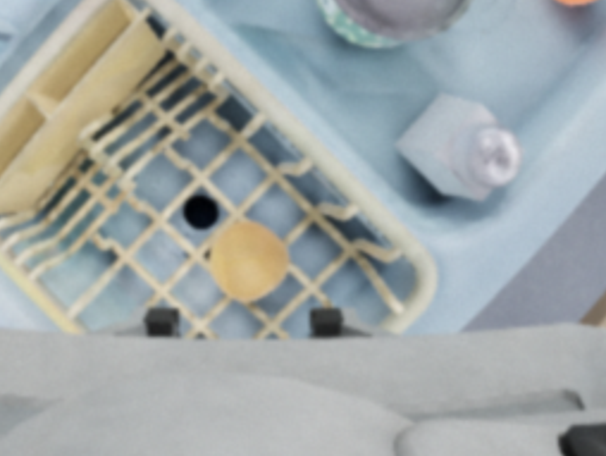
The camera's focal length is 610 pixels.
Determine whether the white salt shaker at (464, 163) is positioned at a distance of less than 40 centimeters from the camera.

Yes.

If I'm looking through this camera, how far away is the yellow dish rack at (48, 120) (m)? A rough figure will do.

0.22 meters.

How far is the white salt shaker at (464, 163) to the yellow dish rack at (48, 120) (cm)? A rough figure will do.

16 centimeters.

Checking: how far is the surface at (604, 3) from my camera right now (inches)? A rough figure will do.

11 inches.

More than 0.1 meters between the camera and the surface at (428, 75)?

Yes.

